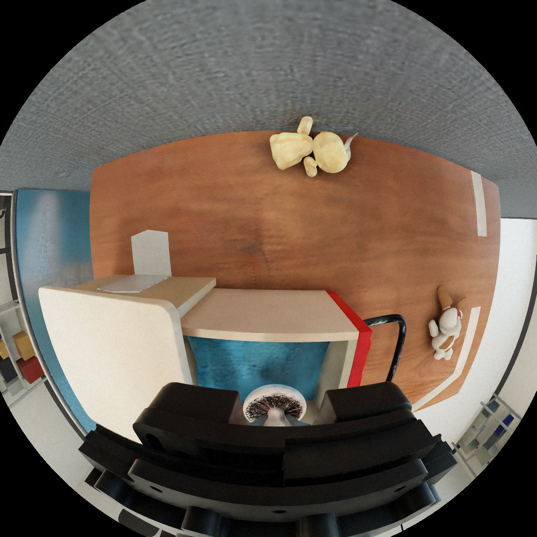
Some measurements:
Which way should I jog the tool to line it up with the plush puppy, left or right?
Right.
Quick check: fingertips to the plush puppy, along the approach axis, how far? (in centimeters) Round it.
Approx. 6 cm.
